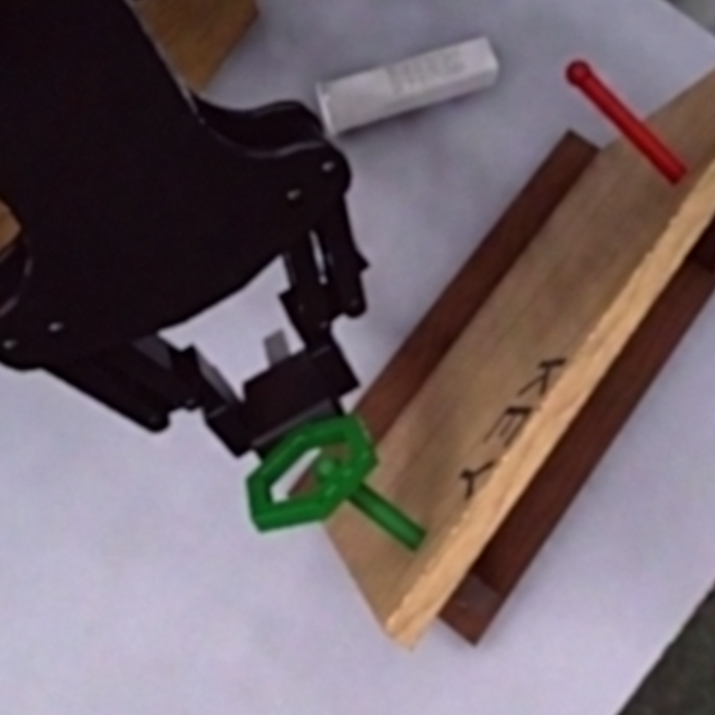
(1) Is the white box at pixel (474, 64) less than 900 mm from the camera? Return a boolean.
Solution: true
(2) Is the spot at (259, 692) less than 180 mm from the camera? Return a boolean.
Solution: false
(3) Is the spot at (157, 559) less than 200 mm from the camera? Return a boolean.
Solution: false
(4) Is the key at pixel (314, 414) less than 130 mm from the camera? Return a boolean.
Solution: false
(5) Is the board at pixel (544, 400) less than 100 mm from the camera? Return a boolean.
Solution: false
(6) Is the spot at (383, 229) less than 220 mm from the camera? Return a boolean.
Solution: false
